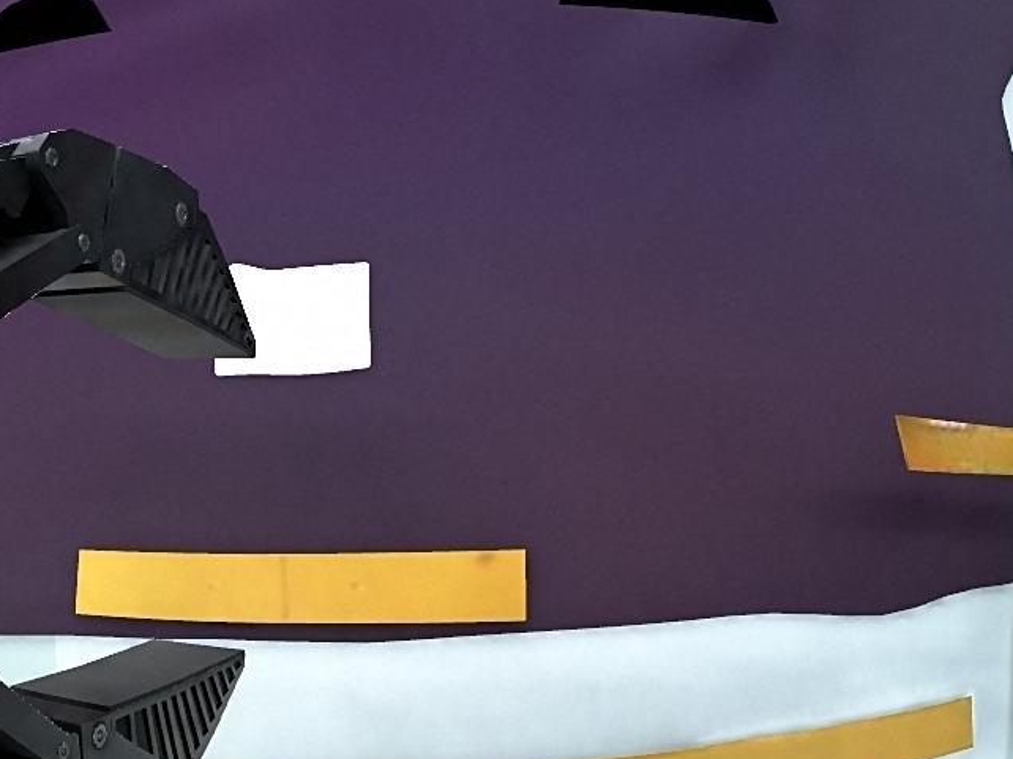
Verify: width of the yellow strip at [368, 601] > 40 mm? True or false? False.
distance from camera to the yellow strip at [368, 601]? About 0.262 m.
